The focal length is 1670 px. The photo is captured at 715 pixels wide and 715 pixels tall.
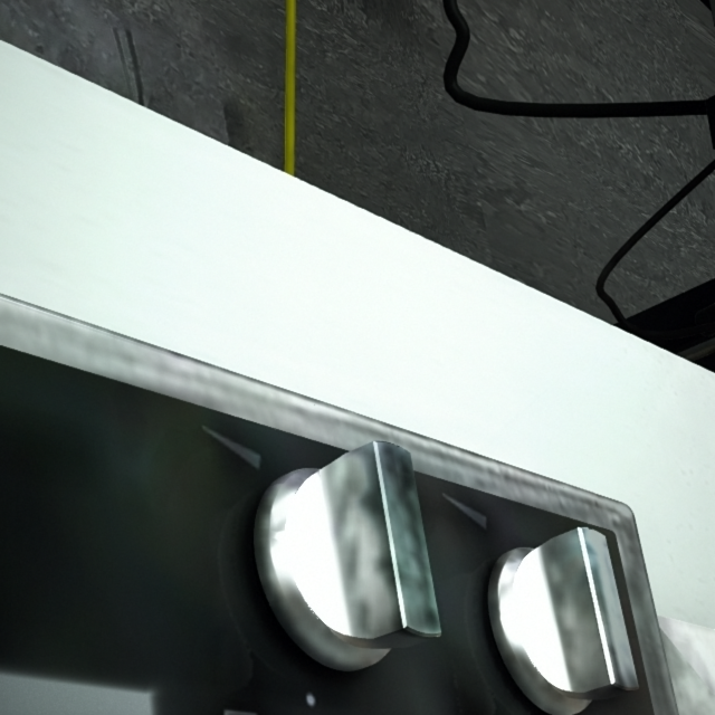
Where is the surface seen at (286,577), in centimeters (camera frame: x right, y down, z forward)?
(-1.4, 4.3, 32.8)

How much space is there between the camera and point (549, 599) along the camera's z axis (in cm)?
39.5

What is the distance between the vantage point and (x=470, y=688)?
0.375 meters

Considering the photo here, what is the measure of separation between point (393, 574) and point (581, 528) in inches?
3.28

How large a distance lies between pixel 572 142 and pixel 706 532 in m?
2.262

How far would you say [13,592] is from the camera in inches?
11.20

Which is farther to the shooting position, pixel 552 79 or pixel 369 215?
pixel 552 79

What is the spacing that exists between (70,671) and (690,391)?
12.01 inches

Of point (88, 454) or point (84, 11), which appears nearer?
point (88, 454)

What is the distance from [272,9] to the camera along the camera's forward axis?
2.165 meters

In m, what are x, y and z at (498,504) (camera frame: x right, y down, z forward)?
(0.035, 0.036, 0.414)

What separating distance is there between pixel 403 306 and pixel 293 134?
5.257 ft

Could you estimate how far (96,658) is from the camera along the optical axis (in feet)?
0.962

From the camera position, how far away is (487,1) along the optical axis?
2.686 metres

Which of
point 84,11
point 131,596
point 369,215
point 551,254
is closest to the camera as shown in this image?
point 131,596

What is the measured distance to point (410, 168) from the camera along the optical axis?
2.282 m

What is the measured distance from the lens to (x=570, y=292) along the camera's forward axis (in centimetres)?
250.7

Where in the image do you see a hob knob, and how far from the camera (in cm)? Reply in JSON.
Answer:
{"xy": [549, 634], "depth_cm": 39.1}
